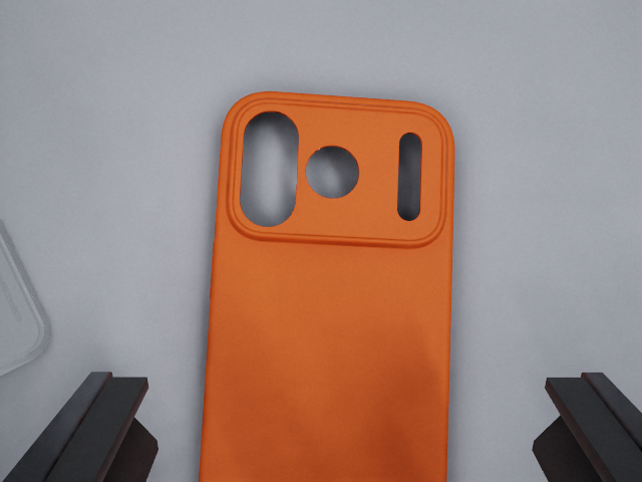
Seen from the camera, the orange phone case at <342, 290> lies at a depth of 6 inches.
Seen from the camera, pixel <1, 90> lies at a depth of 6 inches.
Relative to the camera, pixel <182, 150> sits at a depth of 7 inches.
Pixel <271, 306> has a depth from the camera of 6 inches.
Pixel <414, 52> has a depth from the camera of 7 inches.
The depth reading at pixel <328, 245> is 6 inches.
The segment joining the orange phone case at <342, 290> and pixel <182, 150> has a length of 3 inches.
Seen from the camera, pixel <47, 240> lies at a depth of 6 inches.
